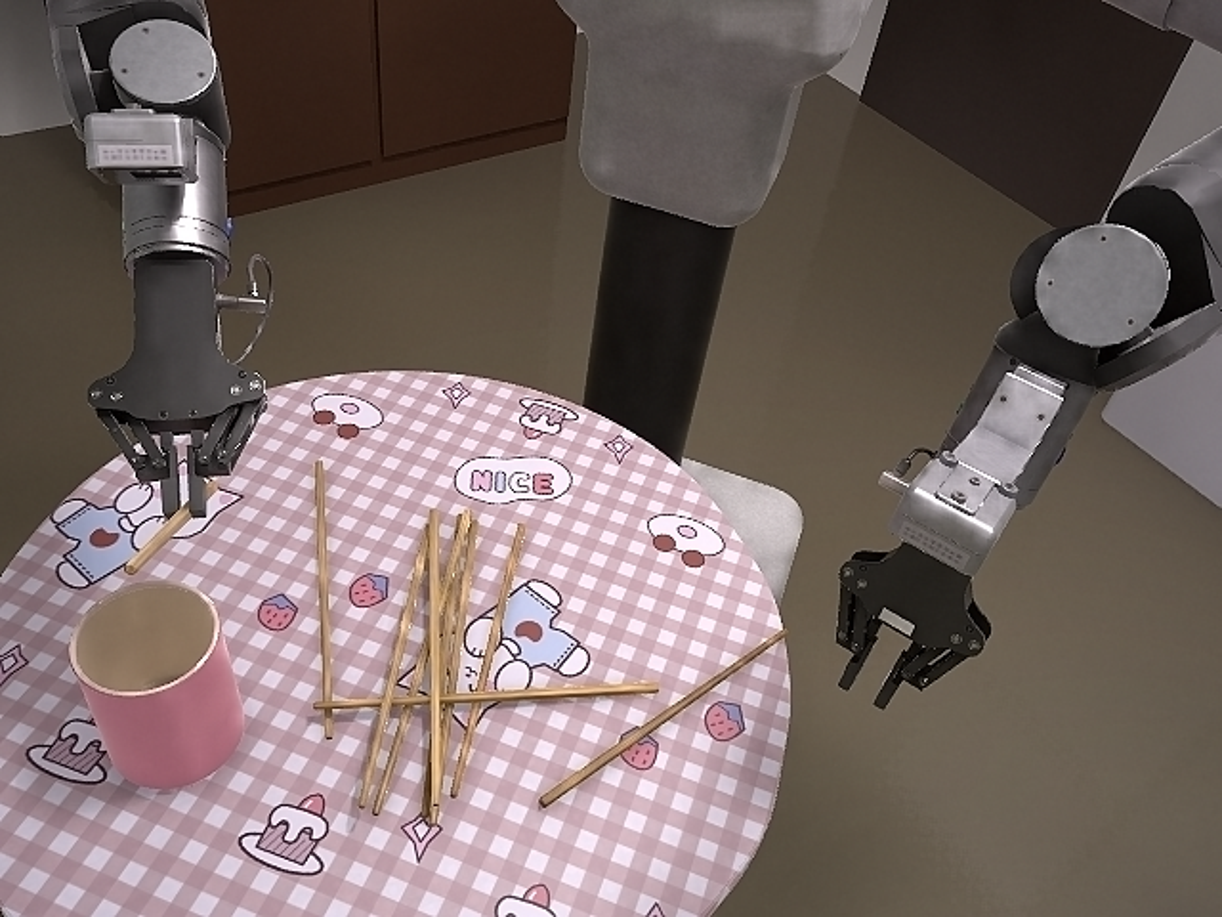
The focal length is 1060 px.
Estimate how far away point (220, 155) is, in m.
0.63
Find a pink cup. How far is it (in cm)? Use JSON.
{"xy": [172, 723], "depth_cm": 63.0}
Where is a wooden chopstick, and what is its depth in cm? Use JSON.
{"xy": [142, 556], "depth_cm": 44.1}
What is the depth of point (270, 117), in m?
2.30
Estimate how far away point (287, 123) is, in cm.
232.8
